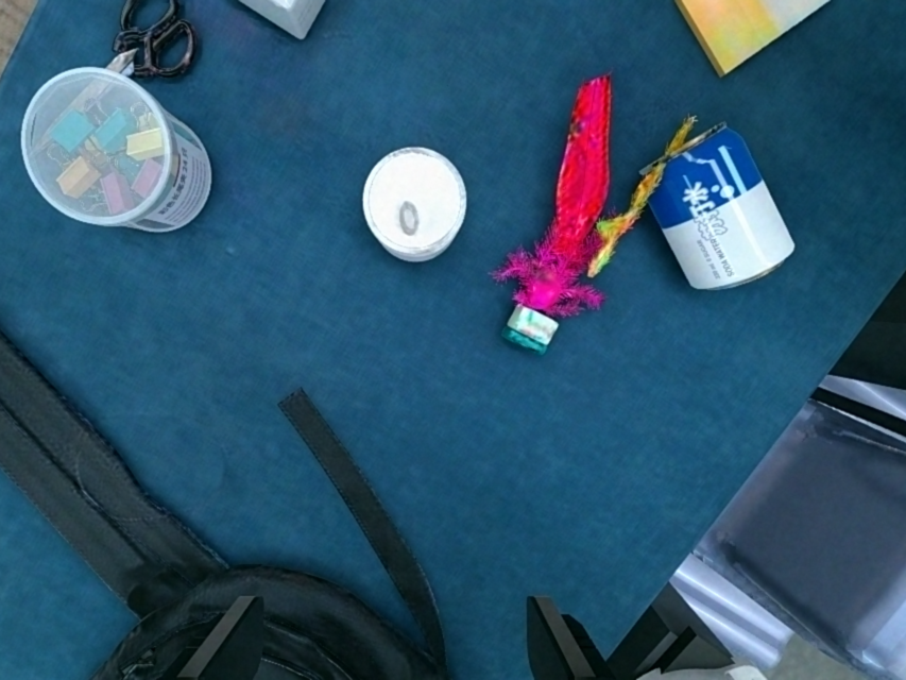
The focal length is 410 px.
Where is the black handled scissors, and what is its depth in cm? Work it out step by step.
Location: (126, 69)
Endpoints: (113, 39), (198, 39)
Span in pixels = 198 - 113 = 85 px
Physical span ≈ 6.5 cm
Distance = focal length · physical span / span in pixels = 410 · 6.5 / 85 = 31.4 cm
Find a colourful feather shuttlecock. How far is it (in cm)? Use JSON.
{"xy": [592, 160], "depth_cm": 29.8}
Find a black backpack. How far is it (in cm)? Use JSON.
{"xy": [132, 551], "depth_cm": 36.5}
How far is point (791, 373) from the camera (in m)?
0.354
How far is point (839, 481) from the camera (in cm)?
44.4
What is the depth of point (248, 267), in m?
0.347
